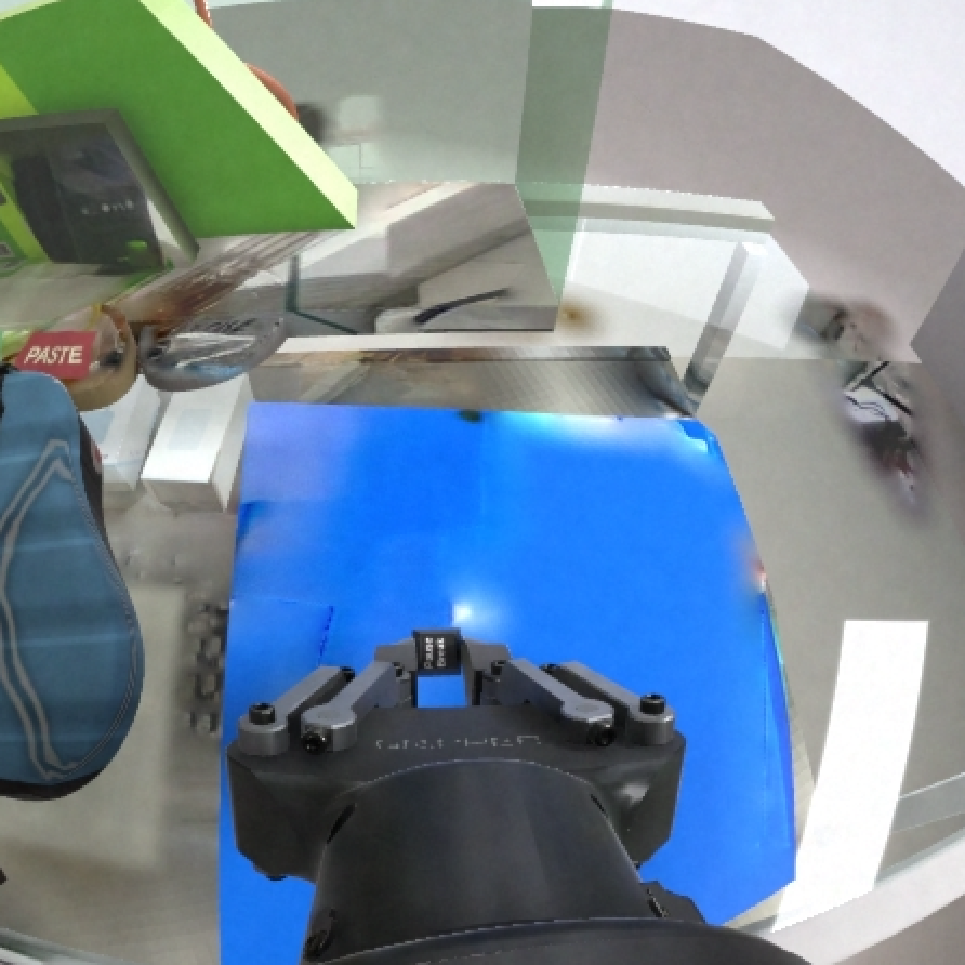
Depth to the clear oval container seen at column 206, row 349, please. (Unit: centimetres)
38.0
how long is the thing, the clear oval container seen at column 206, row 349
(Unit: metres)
0.098
